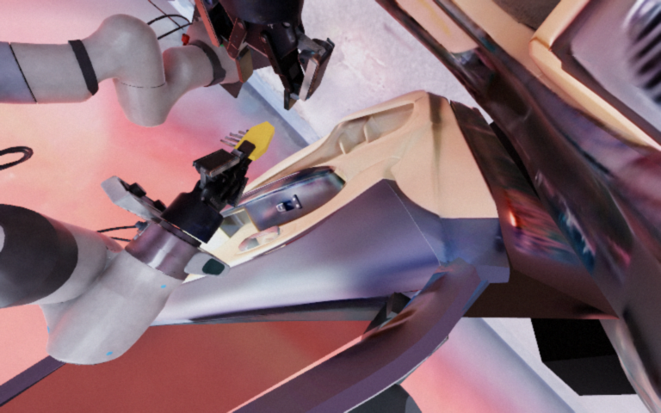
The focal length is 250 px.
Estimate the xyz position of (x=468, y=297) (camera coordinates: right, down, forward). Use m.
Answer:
(0.121, 0.080, 0.222)

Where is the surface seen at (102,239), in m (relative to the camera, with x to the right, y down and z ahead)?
(-0.308, 0.045, 0.342)

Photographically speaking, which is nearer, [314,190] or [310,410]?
[310,410]

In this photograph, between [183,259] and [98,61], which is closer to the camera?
[183,259]

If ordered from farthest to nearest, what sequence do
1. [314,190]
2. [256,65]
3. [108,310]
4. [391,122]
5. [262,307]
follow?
1. [256,65]
2. [391,122]
3. [314,190]
4. [262,307]
5. [108,310]

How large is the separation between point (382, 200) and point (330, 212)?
0.329 ft

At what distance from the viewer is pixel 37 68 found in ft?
1.576

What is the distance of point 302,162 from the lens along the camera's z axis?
105.6 cm

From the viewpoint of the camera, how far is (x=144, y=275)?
1.036 ft

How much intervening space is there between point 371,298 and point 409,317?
0.329 feet

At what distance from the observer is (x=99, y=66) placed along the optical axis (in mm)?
532

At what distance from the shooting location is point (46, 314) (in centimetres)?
30.8

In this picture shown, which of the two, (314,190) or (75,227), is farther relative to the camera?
(314,190)

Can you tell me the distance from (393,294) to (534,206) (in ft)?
0.763

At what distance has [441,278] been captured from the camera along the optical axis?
0.758ft

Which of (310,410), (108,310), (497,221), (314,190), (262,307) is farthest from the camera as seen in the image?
(314,190)

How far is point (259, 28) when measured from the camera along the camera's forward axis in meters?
0.236

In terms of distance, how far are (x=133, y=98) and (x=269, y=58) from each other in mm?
562

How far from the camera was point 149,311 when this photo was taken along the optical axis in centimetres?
32.3

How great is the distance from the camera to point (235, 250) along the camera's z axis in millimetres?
600

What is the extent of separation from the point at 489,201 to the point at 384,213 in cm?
12.2

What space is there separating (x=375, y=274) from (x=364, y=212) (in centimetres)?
10.0

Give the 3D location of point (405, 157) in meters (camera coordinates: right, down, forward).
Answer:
(0.139, -0.091, 0.466)
